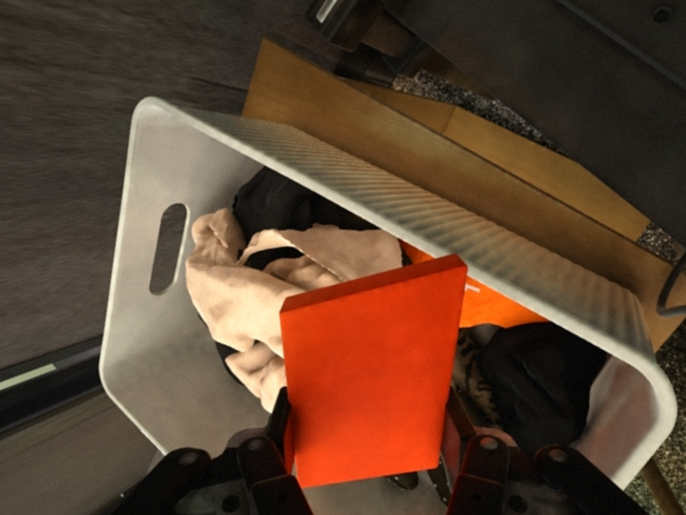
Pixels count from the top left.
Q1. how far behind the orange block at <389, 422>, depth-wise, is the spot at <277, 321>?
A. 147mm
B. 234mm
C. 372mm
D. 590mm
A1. A

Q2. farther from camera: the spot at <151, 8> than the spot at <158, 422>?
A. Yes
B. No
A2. A

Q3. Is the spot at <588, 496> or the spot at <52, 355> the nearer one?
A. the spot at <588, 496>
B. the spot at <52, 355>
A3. A

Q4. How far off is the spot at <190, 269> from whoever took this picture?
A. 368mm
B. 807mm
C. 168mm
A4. A

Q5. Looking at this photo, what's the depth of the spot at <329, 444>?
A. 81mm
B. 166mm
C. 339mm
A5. B

